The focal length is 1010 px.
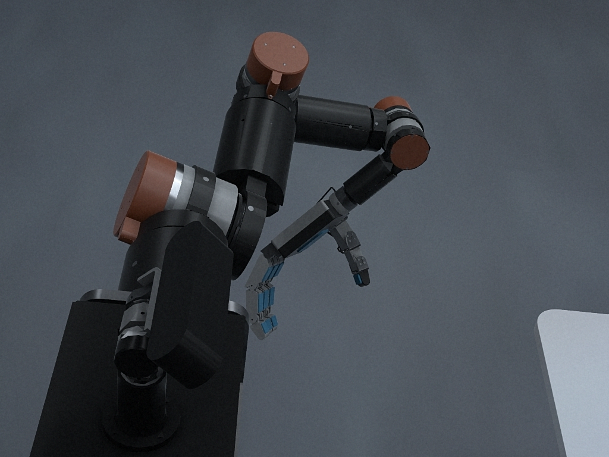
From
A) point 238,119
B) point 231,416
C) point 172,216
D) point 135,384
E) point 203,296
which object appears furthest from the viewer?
point 238,119

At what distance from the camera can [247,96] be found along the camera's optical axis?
1484mm

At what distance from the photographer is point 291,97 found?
61.03 inches

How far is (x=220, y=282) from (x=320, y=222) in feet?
2.623

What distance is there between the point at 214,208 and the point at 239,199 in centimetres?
5.0

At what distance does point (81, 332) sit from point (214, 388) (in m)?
0.151

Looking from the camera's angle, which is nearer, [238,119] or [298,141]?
[238,119]

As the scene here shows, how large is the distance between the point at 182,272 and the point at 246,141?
1.968 ft

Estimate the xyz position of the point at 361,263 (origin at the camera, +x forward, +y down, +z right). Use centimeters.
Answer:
(174.2, 6.1, 9.9)

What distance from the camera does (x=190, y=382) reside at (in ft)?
2.570

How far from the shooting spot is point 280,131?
144.5 centimetres

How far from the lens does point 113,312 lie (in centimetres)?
103.8

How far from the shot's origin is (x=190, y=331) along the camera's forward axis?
2.529 ft

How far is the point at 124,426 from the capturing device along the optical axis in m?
0.912

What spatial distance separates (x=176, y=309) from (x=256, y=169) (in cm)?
60.0

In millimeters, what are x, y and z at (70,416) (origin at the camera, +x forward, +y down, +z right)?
(928, 173, -215)

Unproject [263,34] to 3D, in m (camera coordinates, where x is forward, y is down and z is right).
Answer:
(1.516, -0.291, -0.061)

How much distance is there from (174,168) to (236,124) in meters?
0.166

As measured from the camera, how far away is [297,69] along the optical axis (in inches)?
58.74

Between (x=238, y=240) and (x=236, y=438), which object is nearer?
(x=236, y=438)

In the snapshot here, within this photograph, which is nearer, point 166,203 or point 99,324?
point 99,324

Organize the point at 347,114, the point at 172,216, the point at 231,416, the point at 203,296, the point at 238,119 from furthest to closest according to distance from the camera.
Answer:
1. the point at 347,114
2. the point at 238,119
3. the point at 172,216
4. the point at 231,416
5. the point at 203,296

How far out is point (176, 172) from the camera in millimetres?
1306
